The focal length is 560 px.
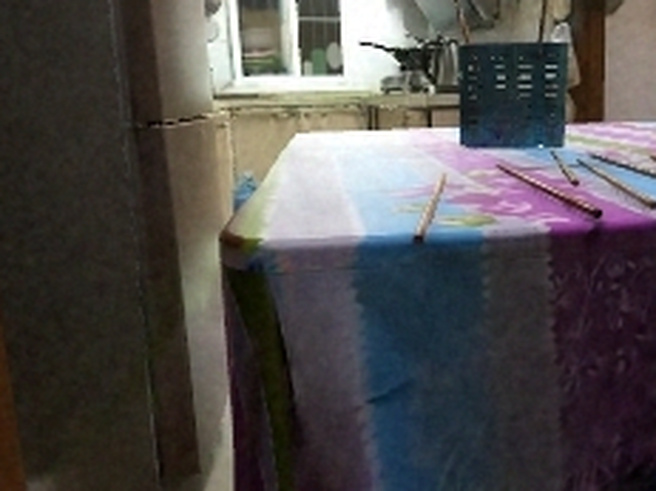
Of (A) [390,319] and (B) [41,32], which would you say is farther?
(B) [41,32]

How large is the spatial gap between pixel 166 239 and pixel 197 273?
148mm

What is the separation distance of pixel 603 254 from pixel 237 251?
0.745ft

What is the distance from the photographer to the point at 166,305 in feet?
3.81

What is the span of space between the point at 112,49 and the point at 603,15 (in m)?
1.56

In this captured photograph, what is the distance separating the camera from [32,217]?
3.670 feet

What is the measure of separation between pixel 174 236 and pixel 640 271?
923 millimetres

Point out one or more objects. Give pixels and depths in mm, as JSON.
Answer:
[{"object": "blue metal utensil holder", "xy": [498, 112], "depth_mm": 704}]

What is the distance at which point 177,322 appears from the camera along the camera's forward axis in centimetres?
116.8

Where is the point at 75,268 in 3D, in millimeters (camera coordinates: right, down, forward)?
(-437, 28, 1143)

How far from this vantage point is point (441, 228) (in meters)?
0.35

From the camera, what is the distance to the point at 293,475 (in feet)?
1.17

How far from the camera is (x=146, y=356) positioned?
3.912 ft

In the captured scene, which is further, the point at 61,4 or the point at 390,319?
the point at 61,4

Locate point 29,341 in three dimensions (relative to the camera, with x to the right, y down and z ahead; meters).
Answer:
(-0.518, 0.161, 1.179)

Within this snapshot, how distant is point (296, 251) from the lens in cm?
33.5

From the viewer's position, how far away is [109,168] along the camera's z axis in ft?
3.60
